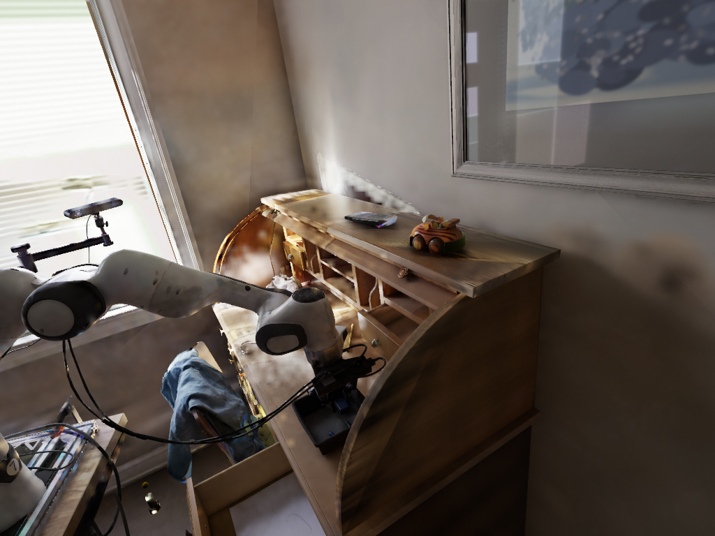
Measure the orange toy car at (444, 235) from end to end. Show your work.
True size ≈ 11.6 cm
Edges: (412, 231), (465, 239)
Size in pixels = √((465 − 412)² + (239 − 231)²) = 54 px
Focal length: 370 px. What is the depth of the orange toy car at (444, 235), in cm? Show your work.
Depth = focal length × true size / size in pixels = 370 × 11.6 / 54 = 79.5 cm
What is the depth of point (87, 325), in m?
0.669
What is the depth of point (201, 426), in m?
0.976
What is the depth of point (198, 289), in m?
0.754
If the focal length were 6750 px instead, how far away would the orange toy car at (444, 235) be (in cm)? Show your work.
Depth = focal length × true size / size in pixels = 6750 × 11.6 / 54 = 1450.0 cm
